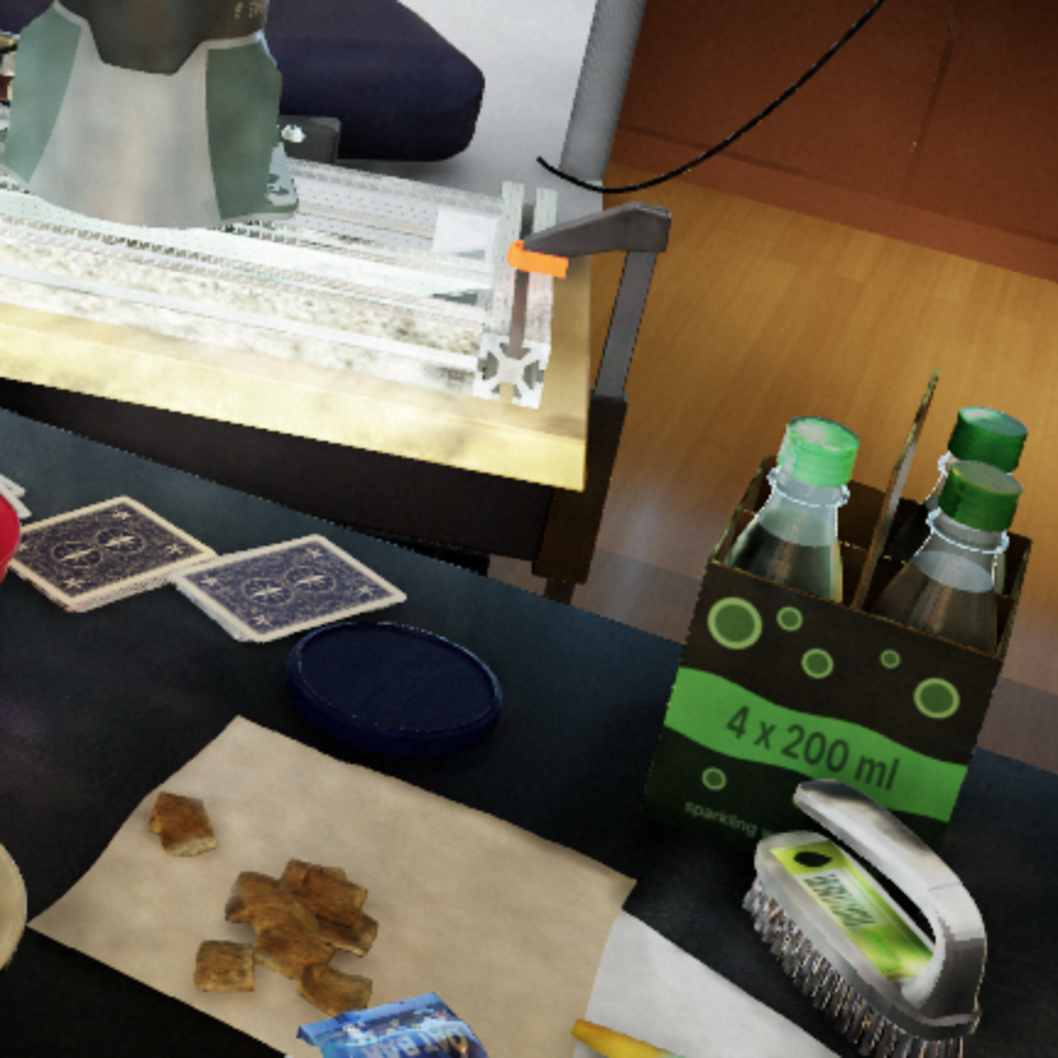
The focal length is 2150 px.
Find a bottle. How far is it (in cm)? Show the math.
Pixel: (811, 459)
Opposite edges: (781, 582), (835, 421)
Size in the image = √((835 - 781)² + (582 - 421)²) = 170 px
Physical size ≈ 6.2 cm
Distance from the camera = focal length · physical size / size in the image = 2150 · 6.2 / 170 = 78.4 cm
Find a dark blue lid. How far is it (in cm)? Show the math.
Pixel: (405, 684)
Opposite edges: (286, 668), (499, 711)
Size in the image = √((499 - 286)² + (711 - 668)²) = 217 px
Physical size ≈ 8.8 cm
Distance from the camera = focal length · physical size / size in the image = 2150 · 8.8 / 217 = 87.2 cm
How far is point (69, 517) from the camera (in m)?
0.970
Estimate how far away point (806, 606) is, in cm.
77.9
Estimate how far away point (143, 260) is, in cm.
120.1
